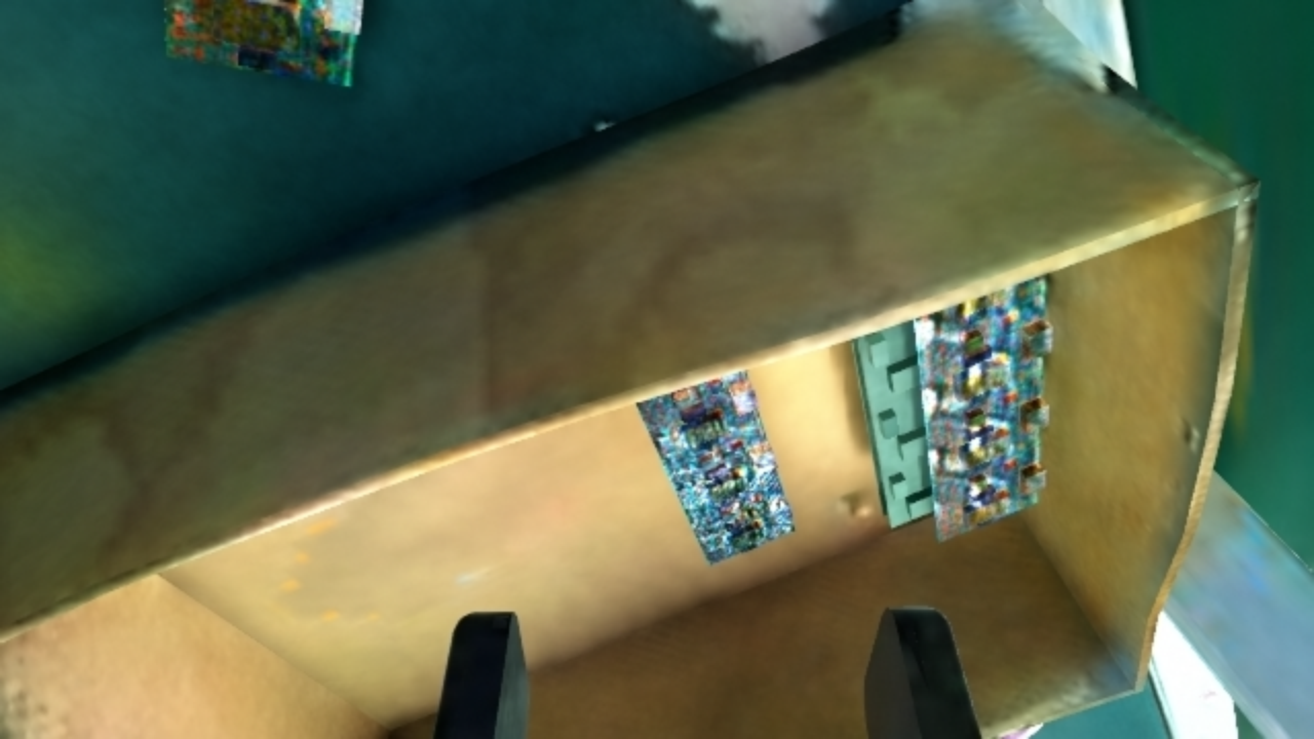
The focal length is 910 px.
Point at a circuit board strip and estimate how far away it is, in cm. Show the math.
Location: (717, 497)
Edge pixels: (673, 485), (767, 443)
Size in the image = sqrt((767 - 673)**2 + (485 - 443)**2) = 103 px
True size ~ 3.0 cm
Depth = focal length * true size / size in the image = 910 * 3.0 / 103 = 26.5 cm
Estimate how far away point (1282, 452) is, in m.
0.380
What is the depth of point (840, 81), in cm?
18.0
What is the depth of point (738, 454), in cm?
26.6
